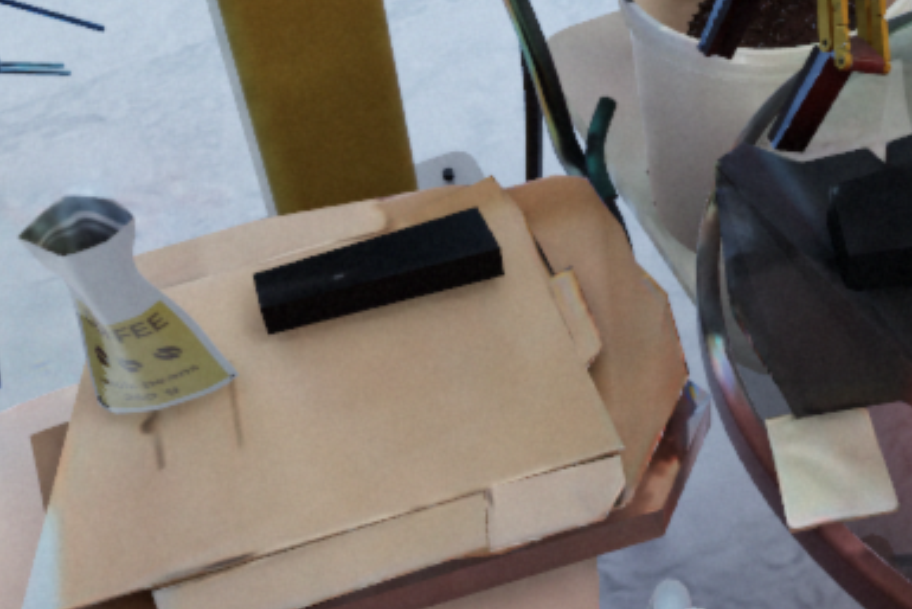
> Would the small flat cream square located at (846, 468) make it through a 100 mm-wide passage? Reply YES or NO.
YES
